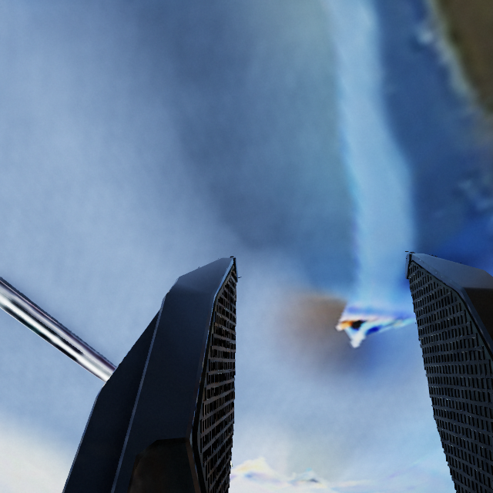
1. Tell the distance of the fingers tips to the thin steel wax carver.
~8.1 centimetres
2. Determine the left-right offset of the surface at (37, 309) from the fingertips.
7.1 centimetres to the left
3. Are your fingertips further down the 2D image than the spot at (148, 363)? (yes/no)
no
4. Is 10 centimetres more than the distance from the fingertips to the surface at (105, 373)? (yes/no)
yes
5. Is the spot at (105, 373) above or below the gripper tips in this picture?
below
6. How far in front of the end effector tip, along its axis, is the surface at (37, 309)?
~2.1 centimetres
